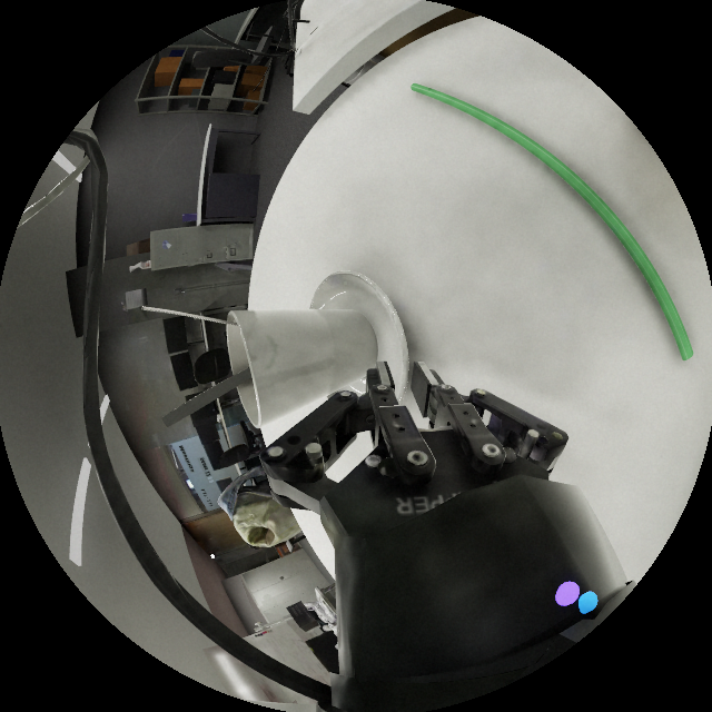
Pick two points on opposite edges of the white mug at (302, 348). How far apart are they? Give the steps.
Actual span ~ 7.2 cm
Endpoints: (302, 309), (302, 408)
Apparent span = 408 - 309 = 99 px
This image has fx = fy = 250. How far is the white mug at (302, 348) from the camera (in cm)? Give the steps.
Distance from the camera = focal length * actual span / apparent span = 250 * 7.2 / 99 = 18.2 cm
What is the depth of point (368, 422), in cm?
12.2
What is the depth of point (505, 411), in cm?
10.3
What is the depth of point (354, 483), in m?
0.071
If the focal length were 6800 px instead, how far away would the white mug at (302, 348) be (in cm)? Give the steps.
Distance from the camera = focal length * actual span / apparent span = 6800 * 7.2 / 99 = 494.5 cm
